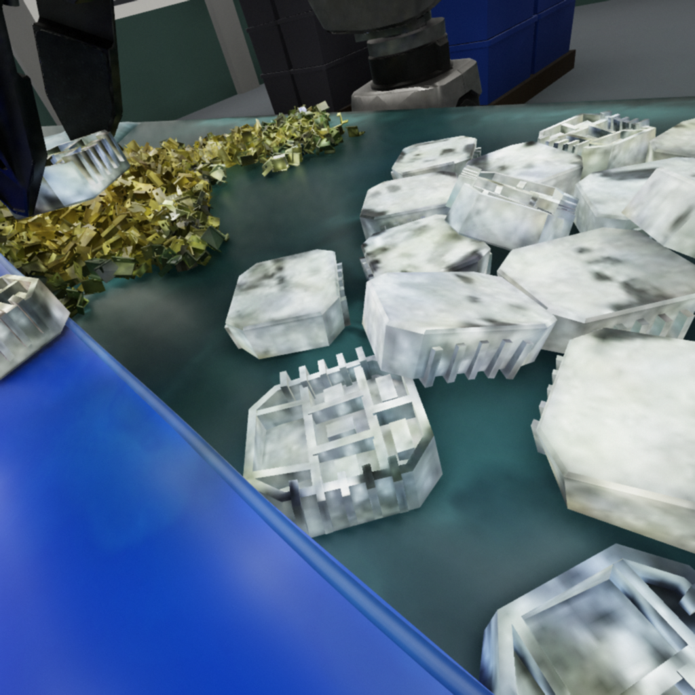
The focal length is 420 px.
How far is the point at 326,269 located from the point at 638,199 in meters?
0.10

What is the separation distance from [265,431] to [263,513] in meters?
0.05

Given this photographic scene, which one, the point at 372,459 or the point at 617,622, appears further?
the point at 372,459

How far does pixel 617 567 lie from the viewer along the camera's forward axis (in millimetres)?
69

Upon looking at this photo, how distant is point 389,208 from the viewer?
0.19 m

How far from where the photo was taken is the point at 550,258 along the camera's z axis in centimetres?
13.2

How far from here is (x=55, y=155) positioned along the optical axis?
18.0 centimetres

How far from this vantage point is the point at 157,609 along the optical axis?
6.3cm

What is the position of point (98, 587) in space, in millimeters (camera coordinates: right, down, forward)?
(-41, 39, 68)

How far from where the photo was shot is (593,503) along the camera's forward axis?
0.274 ft

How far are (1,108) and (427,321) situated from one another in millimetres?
146

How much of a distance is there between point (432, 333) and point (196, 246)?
0.546 feet

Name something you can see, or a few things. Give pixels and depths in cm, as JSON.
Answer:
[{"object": "whitish block", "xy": [98, 167], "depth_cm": 16.7}]

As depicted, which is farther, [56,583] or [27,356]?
[27,356]

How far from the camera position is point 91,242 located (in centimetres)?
25.2

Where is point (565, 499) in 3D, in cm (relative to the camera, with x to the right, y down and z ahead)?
(4.7, 3.3, 8.9)

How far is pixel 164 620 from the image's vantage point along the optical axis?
6.2cm

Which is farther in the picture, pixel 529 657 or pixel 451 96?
pixel 451 96
